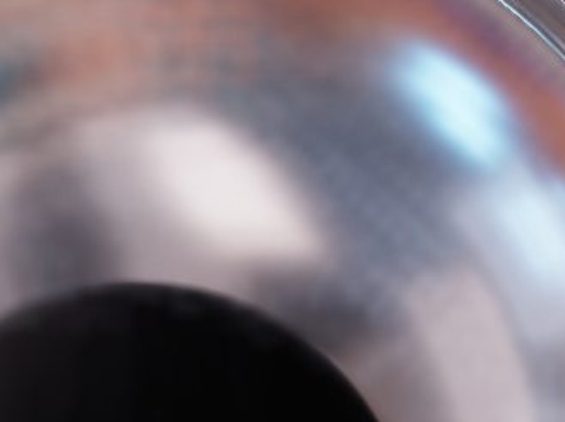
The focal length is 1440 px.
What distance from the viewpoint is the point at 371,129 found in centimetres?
10.2

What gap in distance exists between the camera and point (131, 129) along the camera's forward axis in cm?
10.0

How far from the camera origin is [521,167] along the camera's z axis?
10.7 cm

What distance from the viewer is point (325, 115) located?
0.334 feet

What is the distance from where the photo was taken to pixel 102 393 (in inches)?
3.95

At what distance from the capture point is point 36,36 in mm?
104

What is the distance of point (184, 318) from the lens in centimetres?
9.9

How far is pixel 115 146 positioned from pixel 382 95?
1.9 centimetres

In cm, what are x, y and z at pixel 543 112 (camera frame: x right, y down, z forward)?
(2.0, -0.7, 11.1)

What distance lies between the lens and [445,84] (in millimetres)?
106

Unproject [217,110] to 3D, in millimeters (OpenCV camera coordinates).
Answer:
(-5, -7, 101)
